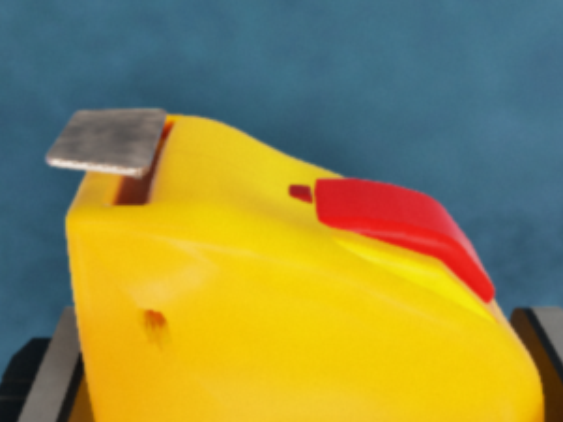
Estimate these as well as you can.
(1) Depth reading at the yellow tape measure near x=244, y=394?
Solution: 8.9 cm or so.
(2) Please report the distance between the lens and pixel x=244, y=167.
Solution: Maybe 9.7 cm.
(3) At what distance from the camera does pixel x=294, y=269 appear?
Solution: The depth is 8.5 cm.
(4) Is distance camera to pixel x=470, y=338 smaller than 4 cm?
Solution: no
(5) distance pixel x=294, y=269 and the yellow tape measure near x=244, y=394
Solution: About 1.8 cm apart.
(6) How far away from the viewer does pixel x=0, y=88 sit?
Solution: Roughly 15.3 cm.
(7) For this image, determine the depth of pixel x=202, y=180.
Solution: Roughly 8.9 cm from the viewpoint.
